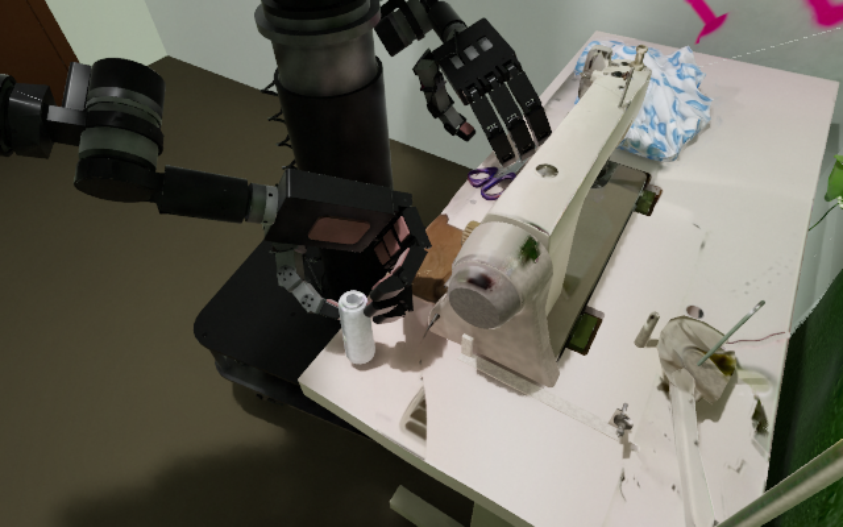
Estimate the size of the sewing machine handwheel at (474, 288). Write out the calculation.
True size ≈ 8.0 cm
Endpoints: (454, 268), (507, 321)
Size in the image = √((507 - 454)² + (321 - 268)²) = 75 px
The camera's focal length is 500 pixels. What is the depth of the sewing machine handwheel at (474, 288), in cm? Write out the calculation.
Distance = focal length · true size / size in the image = 500 · 8.0 / 75 = 53.3 cm
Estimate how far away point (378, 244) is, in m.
0.669
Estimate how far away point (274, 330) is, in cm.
113.6
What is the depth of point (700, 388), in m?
0.603
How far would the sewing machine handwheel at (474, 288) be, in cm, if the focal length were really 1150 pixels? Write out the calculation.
Distance = focal length · true size / size in the image = 1150 · 8.0 / 75 = 122.7 cm
